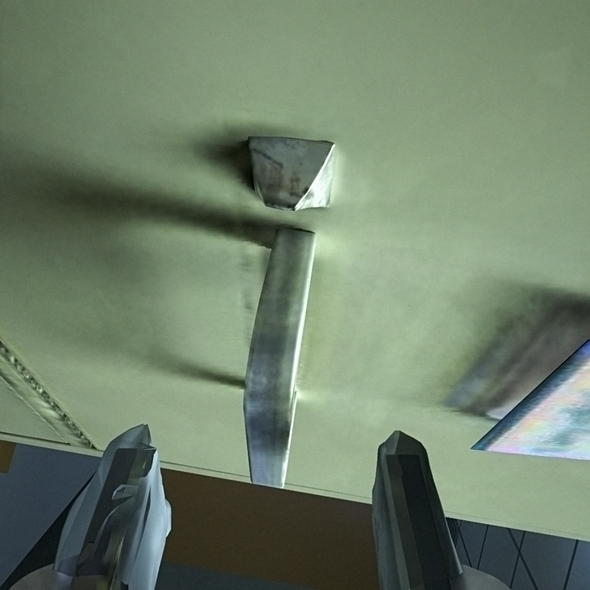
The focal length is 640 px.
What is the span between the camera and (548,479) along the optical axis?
0.770 ft

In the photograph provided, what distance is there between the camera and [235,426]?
241mm

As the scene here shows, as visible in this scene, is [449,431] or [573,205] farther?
[449,431]

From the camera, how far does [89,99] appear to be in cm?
10.0

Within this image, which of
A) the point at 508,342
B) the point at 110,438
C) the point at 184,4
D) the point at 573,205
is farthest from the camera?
the point at 110,438

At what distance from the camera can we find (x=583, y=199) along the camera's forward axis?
101 mm

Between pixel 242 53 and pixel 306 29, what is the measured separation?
0.010 m

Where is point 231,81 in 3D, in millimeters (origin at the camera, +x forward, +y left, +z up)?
(92, 9, 31)

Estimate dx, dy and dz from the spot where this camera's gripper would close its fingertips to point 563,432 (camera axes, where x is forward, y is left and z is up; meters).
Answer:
(0.027, -0.077, 0.000)

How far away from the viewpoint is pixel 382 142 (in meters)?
0.097

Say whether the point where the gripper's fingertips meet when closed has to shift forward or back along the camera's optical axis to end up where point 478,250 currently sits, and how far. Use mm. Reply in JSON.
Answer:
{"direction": "back", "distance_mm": 23}

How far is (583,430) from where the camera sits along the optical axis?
0.165 meters

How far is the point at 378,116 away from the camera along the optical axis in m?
0.093

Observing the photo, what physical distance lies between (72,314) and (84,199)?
59 millimetres

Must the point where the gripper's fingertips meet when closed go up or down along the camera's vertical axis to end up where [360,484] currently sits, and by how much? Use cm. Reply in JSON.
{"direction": "down", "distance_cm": 5.0}

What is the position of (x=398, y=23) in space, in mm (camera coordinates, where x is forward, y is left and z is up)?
(79, -13, 34)

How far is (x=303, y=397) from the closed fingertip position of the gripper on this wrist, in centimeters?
6.2

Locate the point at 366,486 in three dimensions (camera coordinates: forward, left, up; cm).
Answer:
(29.1, -3.3, -8.7)

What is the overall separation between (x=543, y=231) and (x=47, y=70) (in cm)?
8.4

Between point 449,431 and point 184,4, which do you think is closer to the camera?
point 184,4

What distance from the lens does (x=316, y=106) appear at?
0.093 meters

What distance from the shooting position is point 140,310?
16.5 centimetres

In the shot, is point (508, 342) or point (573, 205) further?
point (508, 342)

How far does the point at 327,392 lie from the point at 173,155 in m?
0.106

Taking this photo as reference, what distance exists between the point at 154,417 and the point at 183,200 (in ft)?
0.492

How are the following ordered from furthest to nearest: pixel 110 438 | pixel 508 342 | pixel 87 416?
pixel 110 438
pixel 87 416
pixel 508 342
